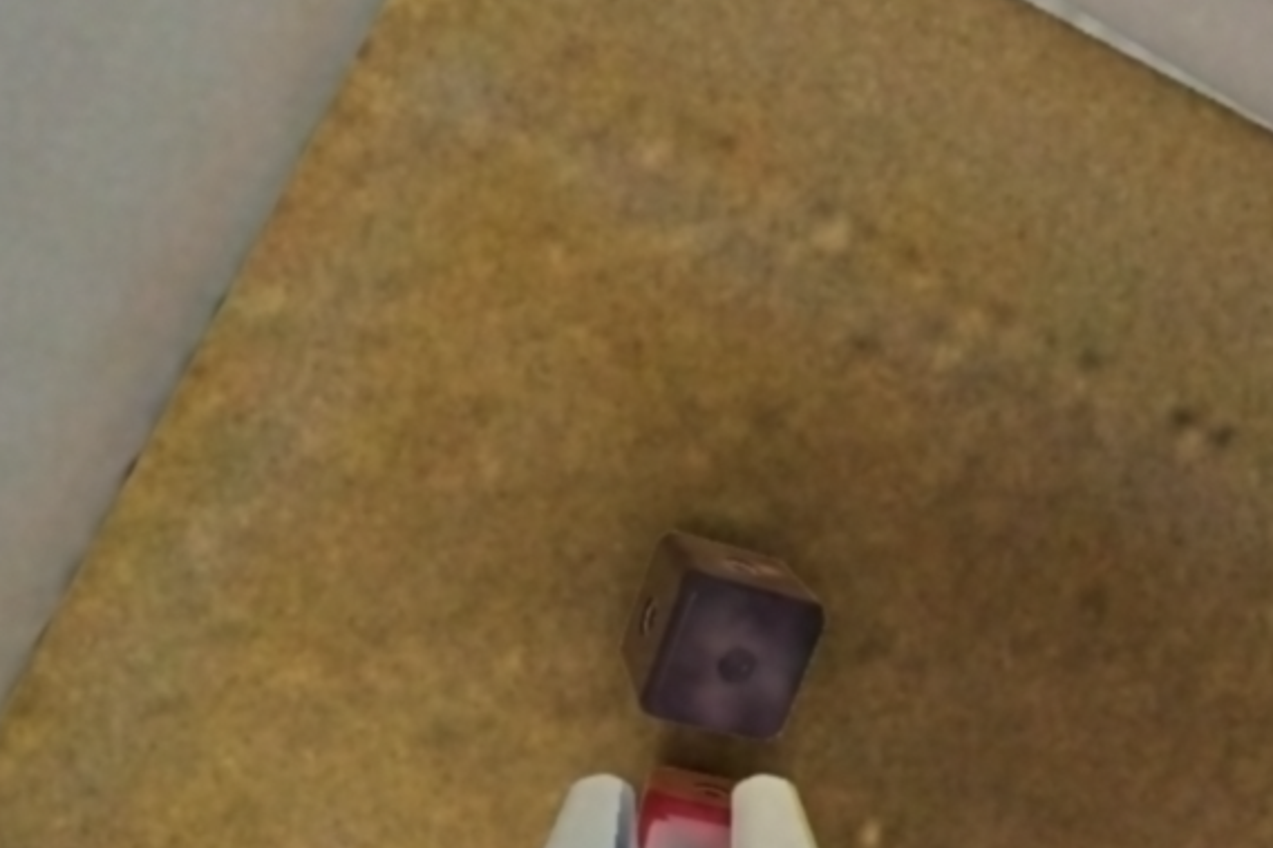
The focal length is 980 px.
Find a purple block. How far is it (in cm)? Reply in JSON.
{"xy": [723, 638], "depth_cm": 21.5}
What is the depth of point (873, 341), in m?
0.261
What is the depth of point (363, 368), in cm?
26.0
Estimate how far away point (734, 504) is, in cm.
26.1
